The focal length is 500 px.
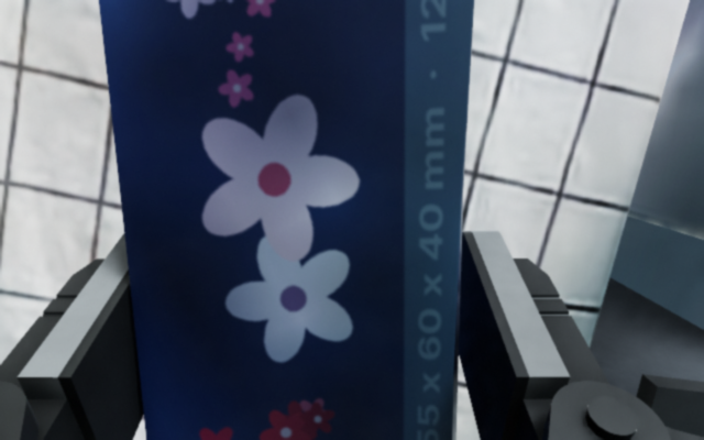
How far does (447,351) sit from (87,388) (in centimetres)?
5.1

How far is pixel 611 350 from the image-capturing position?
301 mm

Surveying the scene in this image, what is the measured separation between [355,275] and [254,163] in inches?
0.89

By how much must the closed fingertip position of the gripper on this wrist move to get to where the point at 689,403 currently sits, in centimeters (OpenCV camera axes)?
(16.0, 7.1, 13.0)

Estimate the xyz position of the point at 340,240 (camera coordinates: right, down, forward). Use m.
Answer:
(-0.002, 0.003, 0.075)

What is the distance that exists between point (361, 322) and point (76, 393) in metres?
0.039

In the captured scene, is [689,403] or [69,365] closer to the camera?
[69,365]

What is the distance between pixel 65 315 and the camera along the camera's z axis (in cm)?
7.1

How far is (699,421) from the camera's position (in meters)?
0.228

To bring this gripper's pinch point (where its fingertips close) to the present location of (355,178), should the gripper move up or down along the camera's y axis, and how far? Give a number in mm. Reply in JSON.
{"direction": "up", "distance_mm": 18}

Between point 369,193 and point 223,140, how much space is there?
23 millimetres

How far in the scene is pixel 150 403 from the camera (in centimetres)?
8.0

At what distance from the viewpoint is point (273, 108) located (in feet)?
0.237

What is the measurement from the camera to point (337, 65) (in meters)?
0.071

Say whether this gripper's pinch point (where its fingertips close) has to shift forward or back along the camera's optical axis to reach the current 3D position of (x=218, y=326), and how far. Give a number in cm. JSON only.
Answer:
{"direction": "back", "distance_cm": 1.8}

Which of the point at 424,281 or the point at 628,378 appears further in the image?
the point at 628,378

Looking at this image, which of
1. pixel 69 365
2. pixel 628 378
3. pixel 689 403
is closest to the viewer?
pixel 69 365

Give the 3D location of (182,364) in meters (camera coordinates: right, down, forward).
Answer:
(-0.027, 0.023, 0.079)

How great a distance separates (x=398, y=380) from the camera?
0.258 feet

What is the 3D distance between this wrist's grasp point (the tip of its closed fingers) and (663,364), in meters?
0.281

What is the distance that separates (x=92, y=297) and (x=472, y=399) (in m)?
0.062

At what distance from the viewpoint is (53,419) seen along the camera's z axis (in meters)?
0.061

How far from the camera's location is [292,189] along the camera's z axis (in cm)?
7.4

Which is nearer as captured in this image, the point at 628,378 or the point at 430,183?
the point at 430,183

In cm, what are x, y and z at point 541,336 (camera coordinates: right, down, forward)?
(2.6, 1.6, 6.8)

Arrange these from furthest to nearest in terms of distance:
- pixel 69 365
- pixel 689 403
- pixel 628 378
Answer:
pixel 628 378
pixel 689 403
pixel 69 365

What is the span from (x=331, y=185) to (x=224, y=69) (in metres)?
0.022
